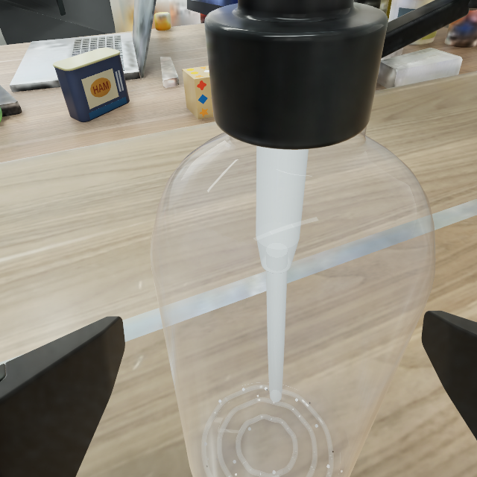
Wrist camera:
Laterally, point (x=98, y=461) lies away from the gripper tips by 73 millimeters left.
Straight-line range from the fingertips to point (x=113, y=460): 116 millimeters.
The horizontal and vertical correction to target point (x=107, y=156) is 148 millimeters left and 32 millimeters up.
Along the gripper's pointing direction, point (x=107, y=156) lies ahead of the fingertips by 307 millimeters.
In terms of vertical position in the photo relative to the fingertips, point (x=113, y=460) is further down.
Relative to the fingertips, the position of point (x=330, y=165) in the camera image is higher.
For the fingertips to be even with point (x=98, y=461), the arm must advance 40 millimeters.
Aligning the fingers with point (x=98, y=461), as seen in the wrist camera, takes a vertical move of 87 millimeters down.
